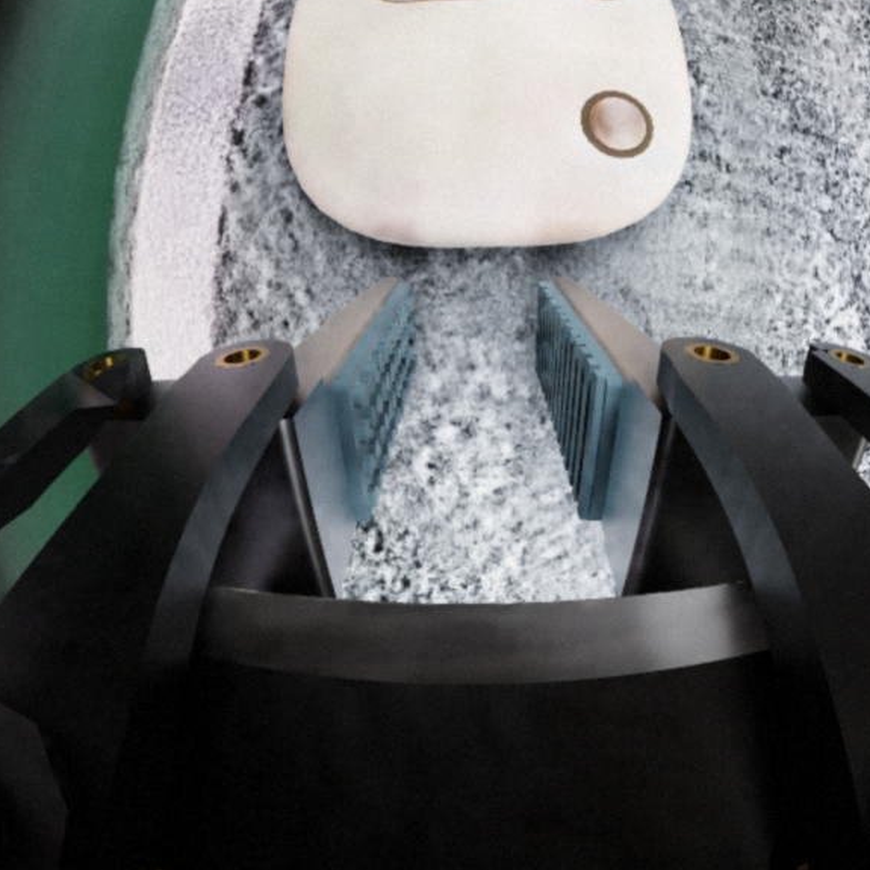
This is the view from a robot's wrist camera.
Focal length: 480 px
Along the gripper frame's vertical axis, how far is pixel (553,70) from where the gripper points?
6.5 centimeters up
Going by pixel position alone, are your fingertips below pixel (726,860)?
No
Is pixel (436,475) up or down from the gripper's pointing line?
Down
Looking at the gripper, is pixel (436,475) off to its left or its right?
Left
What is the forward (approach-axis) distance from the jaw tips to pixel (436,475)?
1.0 centimeters
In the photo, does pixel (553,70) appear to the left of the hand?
No
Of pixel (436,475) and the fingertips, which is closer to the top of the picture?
The fingertips
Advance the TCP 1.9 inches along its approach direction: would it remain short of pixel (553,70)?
No
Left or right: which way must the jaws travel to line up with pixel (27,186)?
Left
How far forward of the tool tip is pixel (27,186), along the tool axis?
5.9 centimeters
